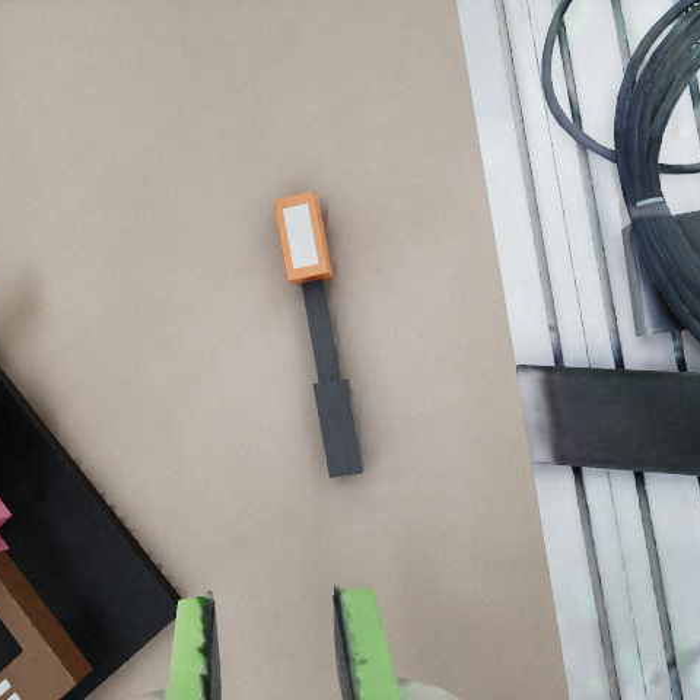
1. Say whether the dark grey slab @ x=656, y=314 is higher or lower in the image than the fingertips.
Higher.
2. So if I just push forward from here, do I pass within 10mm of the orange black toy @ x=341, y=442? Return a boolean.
False
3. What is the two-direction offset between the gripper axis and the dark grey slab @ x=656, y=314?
Right by 203mm and up by 27mm.
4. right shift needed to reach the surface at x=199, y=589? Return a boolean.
False
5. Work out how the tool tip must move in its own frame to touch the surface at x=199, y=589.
Left by 26mm, down by 59mm and forward by 99mm.
